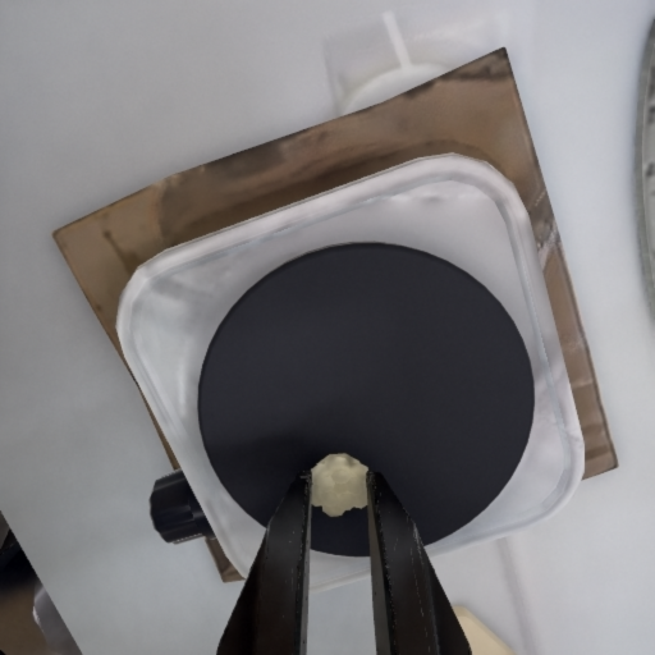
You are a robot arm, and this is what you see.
Find the distance between the spot at <425, 97> and the camera. Answer in a sentence.
Along the camera's viewing axis, the spot at <425, 97> is 166 millimetres out.

At what distance from the camera does the spot at <514, 361> appear? Answer in a sentence.
From the lens, the spot at <514, 361> is about 130 millimetres away.

Between the spot at <425, 97> and the white hot plate seen at <369, 271>, how far is it? Answer in a sentence.
The actual distance between the white hot plate seen at <369, 271> and the spot at <425, 97> is close to 87 millimetres.

